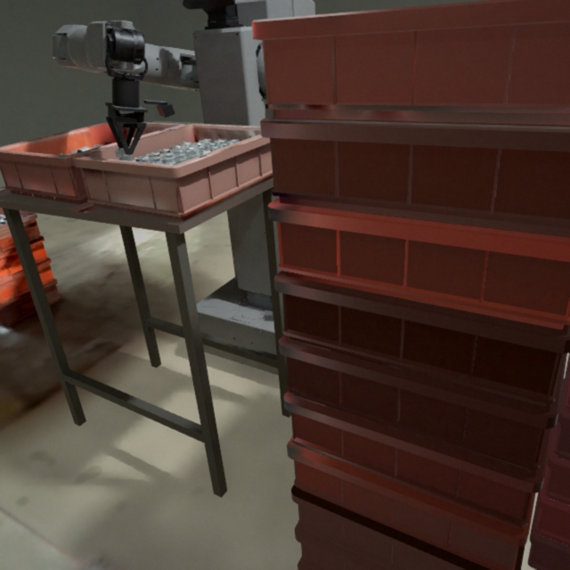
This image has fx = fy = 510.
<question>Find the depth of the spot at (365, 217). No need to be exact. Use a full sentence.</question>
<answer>The z-distance from the camera to the spot at (365, 217) is 0.68 m.</answer>
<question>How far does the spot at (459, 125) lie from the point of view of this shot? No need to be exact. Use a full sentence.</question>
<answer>The spot at (459, 125) lies at roughly 0.57 m from the camera.</answer>
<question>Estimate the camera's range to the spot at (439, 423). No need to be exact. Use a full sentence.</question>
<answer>Measured from the camera, the spot at (439, 423) is 0.78 m away.</answer>
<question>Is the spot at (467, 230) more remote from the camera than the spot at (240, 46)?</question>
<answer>no</answer>
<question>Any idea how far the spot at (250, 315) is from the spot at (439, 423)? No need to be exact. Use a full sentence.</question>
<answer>The direct distance between the spot at (250, 315) and the spot at (439, 423) works out to 1.17 m.</answer>
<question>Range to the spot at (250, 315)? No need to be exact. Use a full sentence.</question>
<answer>The range from the camera to the spot at (250, 315) is 1.89 m.</answer>
